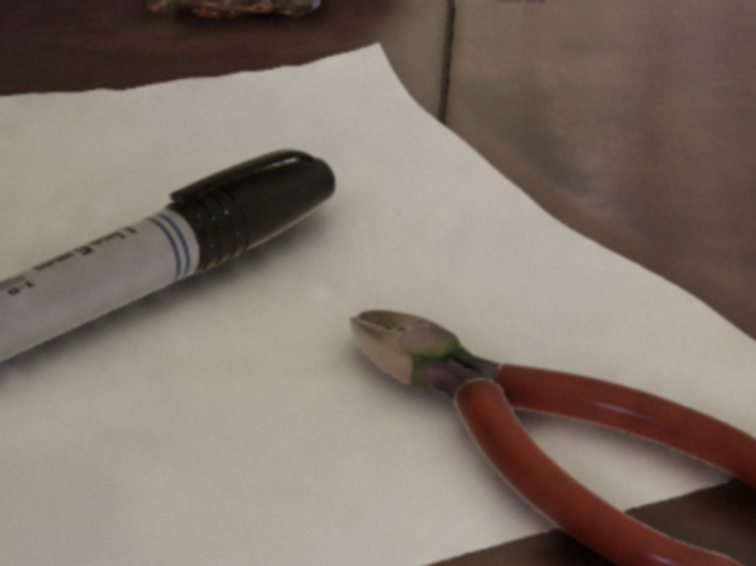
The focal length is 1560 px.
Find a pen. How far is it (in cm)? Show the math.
Position in the image: (158, 256)
Opposite edges: (20, 272), (49, 338)
Span in pixels = sqrt((49 - 20)^2 + (338 - 272)^2) = 72 px
True span ≈ 1.7 cm
Depth = focal length * true span / span in pixels = 1560 * 1.7 / 72 = 36.8 cm
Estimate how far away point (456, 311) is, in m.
0.386
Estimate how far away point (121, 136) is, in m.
0.484
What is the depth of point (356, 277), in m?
0.401
